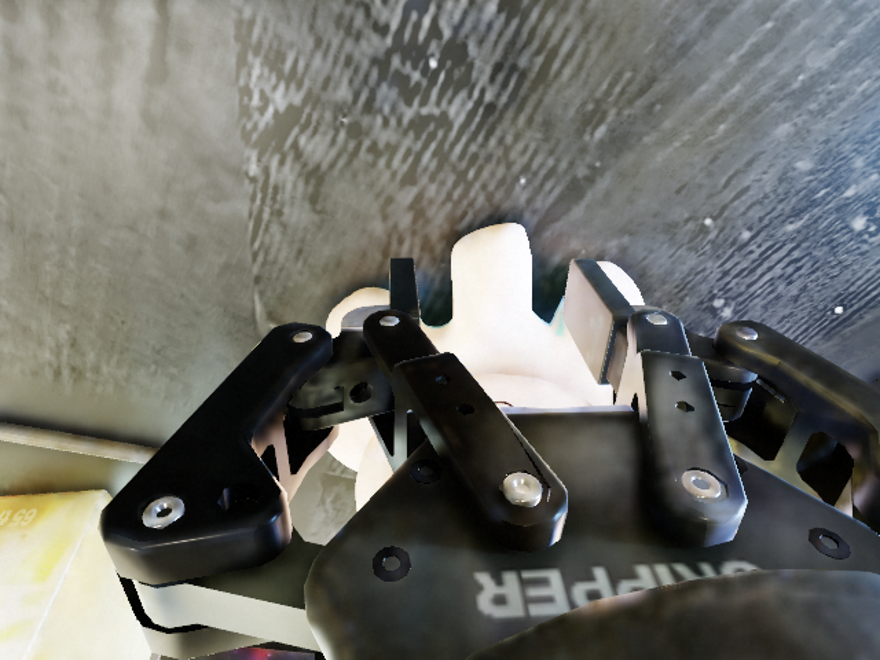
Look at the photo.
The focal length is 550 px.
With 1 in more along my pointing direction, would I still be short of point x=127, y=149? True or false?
True.

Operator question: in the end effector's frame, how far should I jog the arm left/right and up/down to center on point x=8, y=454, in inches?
Left: 9.4 in, then down: 5.1 in.

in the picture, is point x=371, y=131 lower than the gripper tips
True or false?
False.

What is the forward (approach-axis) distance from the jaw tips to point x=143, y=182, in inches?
1.9 in.

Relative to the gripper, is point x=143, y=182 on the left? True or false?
True.

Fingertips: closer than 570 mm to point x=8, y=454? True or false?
True.

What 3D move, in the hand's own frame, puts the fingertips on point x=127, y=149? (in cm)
Left: 11.8 cm, then up: 3.3 cm, then forward: 4.5 cm.

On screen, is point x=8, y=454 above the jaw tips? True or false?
False.

